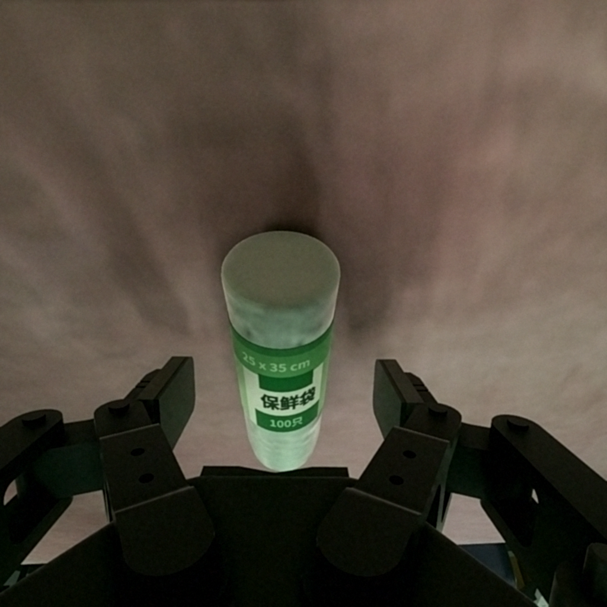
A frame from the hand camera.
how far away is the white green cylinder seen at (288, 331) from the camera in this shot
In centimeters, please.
The distance from the camera to the white green cylinder seen at (288, 331) is 11.3 centimeters.
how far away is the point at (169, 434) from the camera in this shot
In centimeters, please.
The distance from the camera to the point at (169, 434) is 12.2 centimeters.
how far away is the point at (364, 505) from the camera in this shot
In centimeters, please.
The distance from the camera to the point at (364, 505) is 6.2 centimeters.
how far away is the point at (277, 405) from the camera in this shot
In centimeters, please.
The distance from the camera to the point at (277, 405) is 14.2 centimeters.
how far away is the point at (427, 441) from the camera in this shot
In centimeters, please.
The distance from the camera to the point at (427, 441) is 8.5 centimeters.
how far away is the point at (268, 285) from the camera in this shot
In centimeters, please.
The distance from the camera to the point at (268, 285) is 11.1 centimeters.
